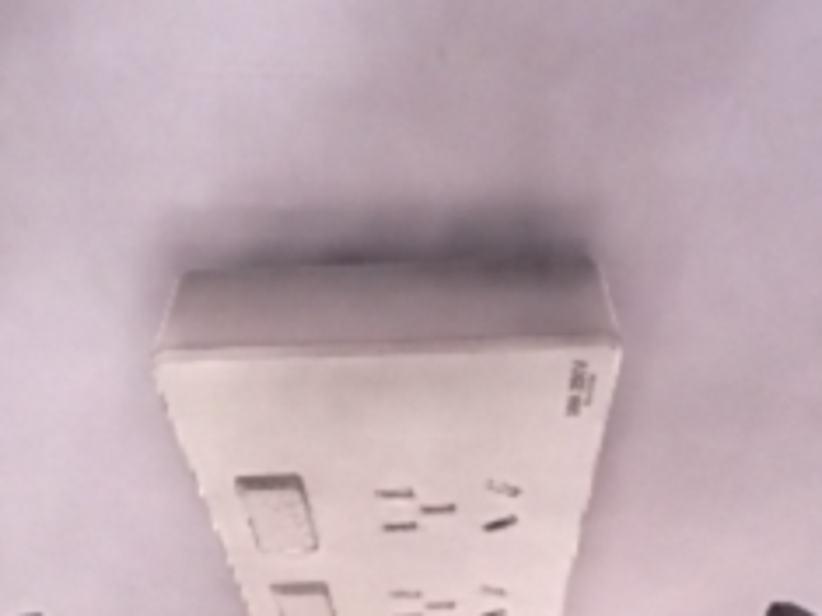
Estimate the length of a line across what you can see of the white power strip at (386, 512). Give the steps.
True size ≈ 8.5 cm
Endpoints: (209, 519), (587, 505)
Size in the image = √((587 − 209)² + (519 − 505)²) = 378 px
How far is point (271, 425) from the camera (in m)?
0.137
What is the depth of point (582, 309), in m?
0.131
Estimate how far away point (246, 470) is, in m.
0.146
